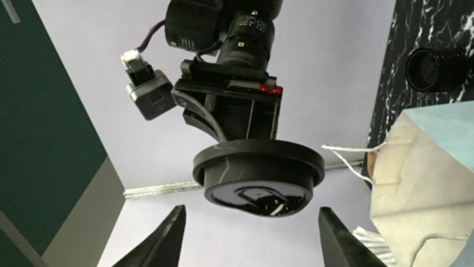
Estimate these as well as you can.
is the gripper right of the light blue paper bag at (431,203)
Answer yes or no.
no

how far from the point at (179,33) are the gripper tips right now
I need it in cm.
22.5

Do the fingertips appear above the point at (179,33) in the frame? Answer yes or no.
no

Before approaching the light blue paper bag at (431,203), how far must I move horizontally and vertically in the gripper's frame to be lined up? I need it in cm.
right: 28.8 and down: 12.2

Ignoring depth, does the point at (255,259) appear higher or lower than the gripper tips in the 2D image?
lower

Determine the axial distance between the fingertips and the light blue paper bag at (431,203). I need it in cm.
22.4

